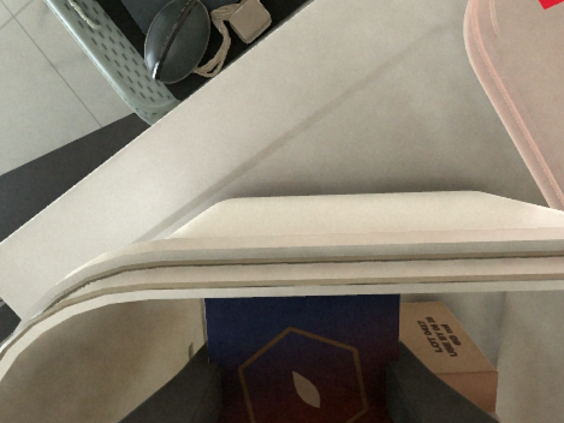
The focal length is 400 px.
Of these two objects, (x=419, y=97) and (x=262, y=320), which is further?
(x=419, y=97)

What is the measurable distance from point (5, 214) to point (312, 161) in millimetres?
1090

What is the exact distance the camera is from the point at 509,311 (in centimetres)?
19.0

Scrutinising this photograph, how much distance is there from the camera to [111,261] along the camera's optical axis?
73 millimetres

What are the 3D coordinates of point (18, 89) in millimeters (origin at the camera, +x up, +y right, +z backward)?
(357, -772, -1159)

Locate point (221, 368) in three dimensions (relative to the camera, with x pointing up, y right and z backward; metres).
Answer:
(-0.031, -0.012, -0.077)

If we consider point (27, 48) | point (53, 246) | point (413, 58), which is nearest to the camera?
point (413, 58)

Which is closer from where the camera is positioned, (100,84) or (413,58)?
(413,58)

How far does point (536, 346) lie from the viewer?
172 millimetres

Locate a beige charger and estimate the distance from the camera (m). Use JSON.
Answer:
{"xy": [241, 18], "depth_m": 0.434}

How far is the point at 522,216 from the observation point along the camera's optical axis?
11.6 centimetres

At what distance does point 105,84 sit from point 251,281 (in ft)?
4.136

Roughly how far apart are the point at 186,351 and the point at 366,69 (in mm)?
147

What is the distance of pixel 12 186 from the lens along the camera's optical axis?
3.236 feet

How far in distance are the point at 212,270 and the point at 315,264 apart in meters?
0.018

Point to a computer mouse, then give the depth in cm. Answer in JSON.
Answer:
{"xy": [173, 54], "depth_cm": 43.2}

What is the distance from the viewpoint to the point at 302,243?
74mm

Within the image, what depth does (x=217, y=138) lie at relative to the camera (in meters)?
0.181

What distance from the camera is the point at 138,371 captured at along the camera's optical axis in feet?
0.433
